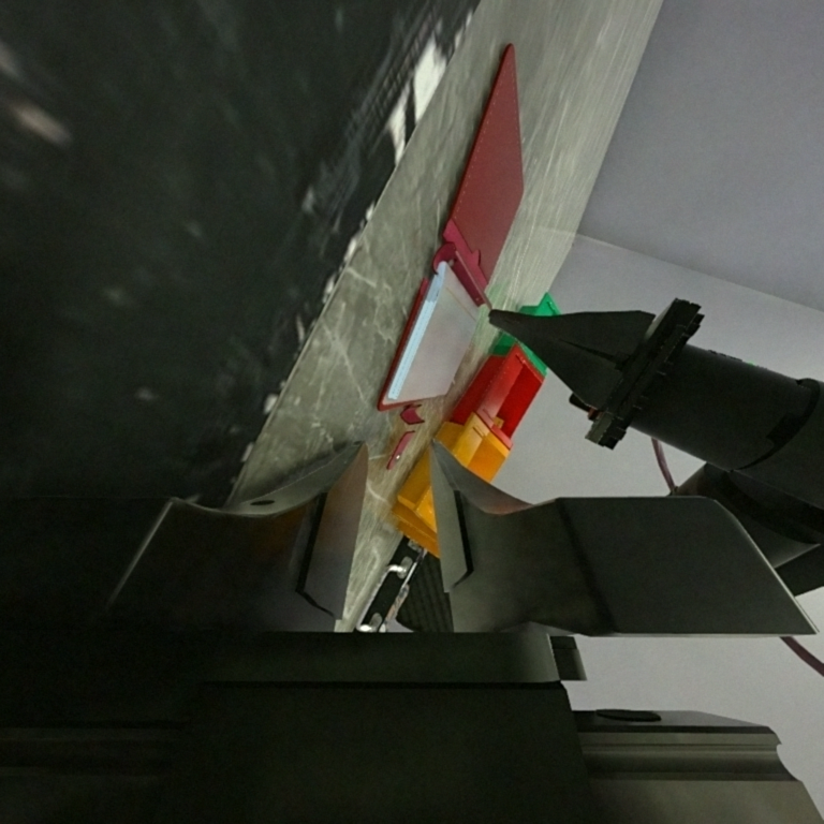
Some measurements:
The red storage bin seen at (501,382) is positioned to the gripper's right.
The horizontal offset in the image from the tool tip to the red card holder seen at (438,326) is 0.8 inches right.
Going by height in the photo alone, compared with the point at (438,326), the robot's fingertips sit lower.
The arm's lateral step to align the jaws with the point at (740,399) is 6.6 inches right.
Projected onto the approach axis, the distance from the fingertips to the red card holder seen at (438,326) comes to 2.1 inches.
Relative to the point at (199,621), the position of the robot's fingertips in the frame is higher.
